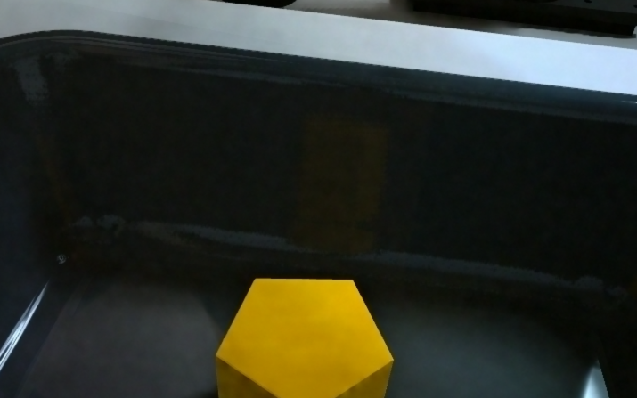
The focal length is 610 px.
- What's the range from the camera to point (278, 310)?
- approximately 144 millimetres
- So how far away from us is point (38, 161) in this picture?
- approximately 192 millimetres
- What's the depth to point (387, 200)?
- approximately 198 millimetres
